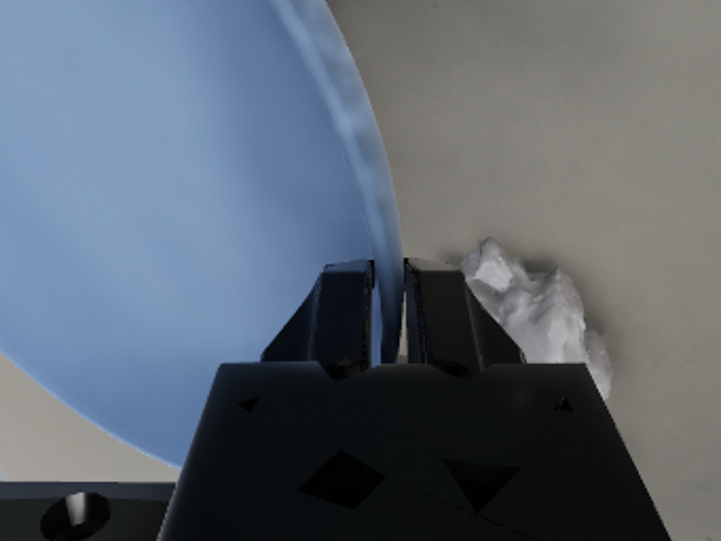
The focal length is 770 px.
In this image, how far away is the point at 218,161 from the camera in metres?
0.171

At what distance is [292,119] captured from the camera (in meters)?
0.150

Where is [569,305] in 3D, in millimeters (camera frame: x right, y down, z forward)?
(59, 9, 216)

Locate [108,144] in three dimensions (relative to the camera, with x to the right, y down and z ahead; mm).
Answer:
(-63, -32, 191)

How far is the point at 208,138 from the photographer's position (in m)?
0.168

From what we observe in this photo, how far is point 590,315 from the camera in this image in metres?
0.229

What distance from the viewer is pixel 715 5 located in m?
0.154

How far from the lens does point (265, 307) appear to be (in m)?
0.196

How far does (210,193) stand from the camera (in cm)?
18.0

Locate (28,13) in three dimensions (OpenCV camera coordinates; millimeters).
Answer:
(-77, -60, 177)

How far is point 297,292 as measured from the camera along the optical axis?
184mm

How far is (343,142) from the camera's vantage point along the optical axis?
0.355ft
